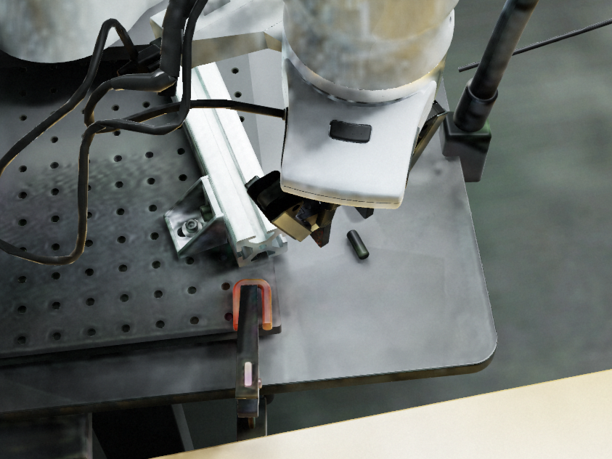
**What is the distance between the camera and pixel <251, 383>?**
around 790 mm

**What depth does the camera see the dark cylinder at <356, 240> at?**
around 890 mm

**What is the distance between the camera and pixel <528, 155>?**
around 1847 mm

